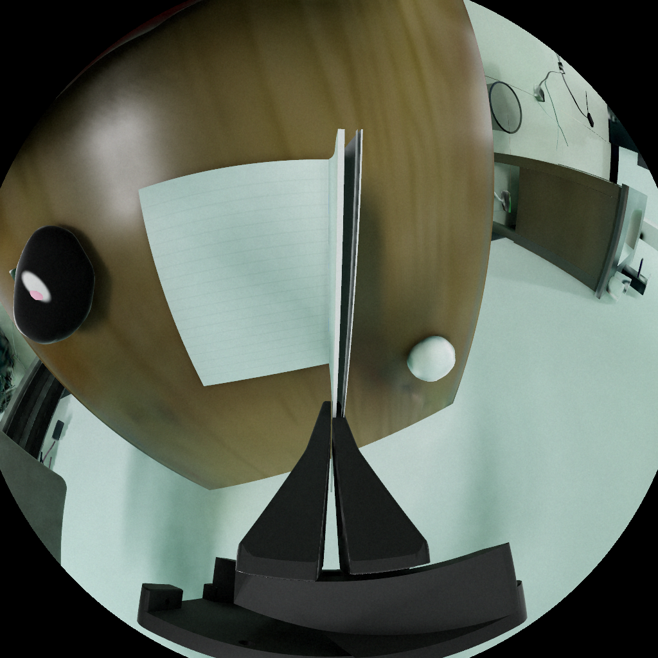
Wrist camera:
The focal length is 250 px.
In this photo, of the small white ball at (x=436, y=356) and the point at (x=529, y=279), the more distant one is the point at (x=529, y=279).
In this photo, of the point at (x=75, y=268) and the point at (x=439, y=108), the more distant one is the point at (x=439, y=108).
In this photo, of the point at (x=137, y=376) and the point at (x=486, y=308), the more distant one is the point at (x=486, y=308).
